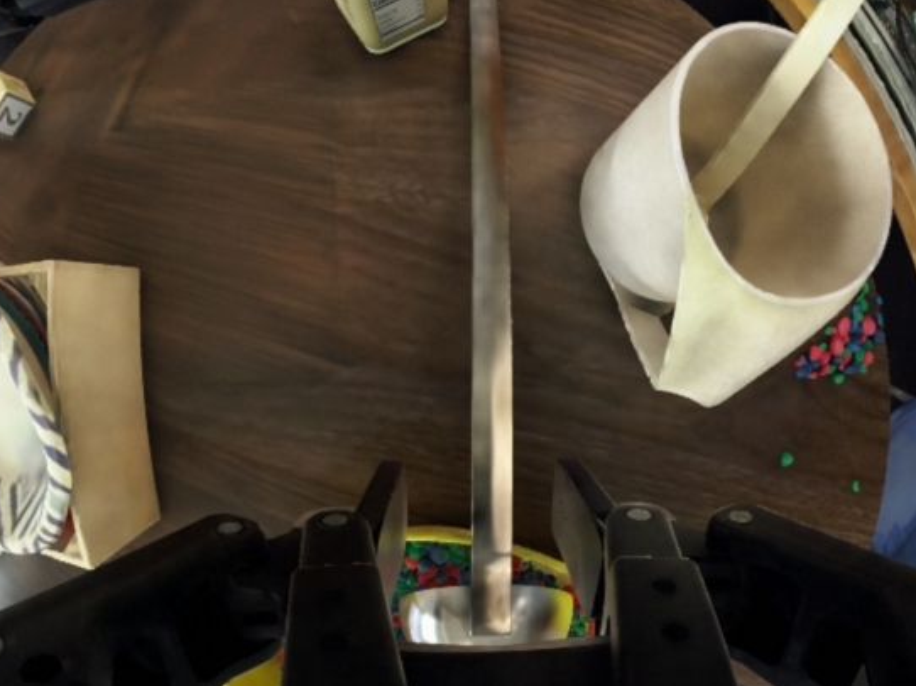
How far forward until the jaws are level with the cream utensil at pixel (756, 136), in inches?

About 0.3 in

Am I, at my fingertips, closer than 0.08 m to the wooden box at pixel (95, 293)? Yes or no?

No

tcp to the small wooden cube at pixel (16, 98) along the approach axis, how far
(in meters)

About 0.068 m

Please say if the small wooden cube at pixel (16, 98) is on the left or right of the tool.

Left

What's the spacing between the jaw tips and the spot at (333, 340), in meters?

About 0.108 m

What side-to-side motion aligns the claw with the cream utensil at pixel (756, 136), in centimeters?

Right by 8.7 cm

